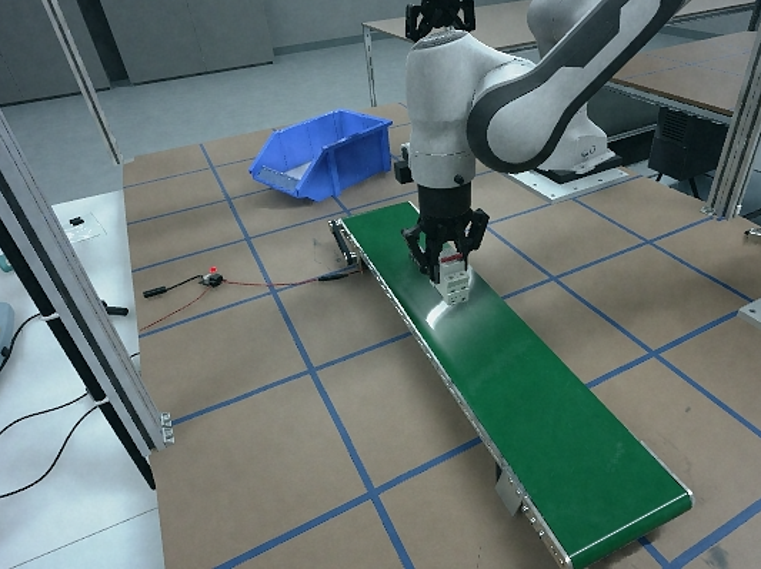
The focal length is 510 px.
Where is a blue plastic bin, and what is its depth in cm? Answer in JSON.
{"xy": [334, 170], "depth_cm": 127.3}
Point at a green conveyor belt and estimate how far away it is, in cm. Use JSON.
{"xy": [513, 380], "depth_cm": 68.4}
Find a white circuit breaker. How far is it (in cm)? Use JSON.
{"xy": [454, 288], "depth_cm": 77.6}
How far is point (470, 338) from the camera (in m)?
0.753
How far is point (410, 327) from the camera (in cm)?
80.8
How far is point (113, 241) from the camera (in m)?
1.339
